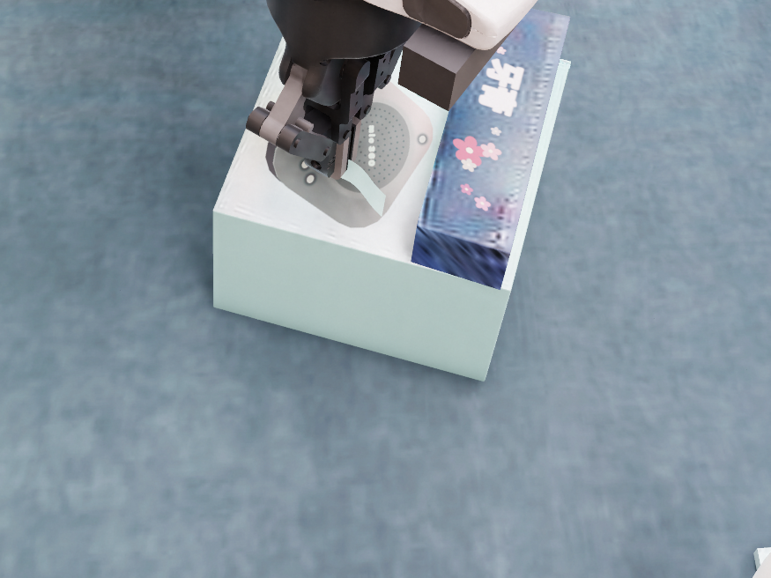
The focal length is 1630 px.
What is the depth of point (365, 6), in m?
0.690
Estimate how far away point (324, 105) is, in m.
0.767
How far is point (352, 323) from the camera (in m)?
0.909
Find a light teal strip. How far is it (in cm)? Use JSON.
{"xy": [374, 196], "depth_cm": 83.2}
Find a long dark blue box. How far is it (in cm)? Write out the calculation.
Location: (469, 150)
Opposite edges: (443, 129), (535, 153)
Apparent size = sqrt((535 - 443)^2 + (153 - 129)^2) = 95 px
Real size ≈ 4.9 cm
Distance from the camera = focal length * real size / apparent size = 1630 * 4.9 / 95 = 84.1 cm
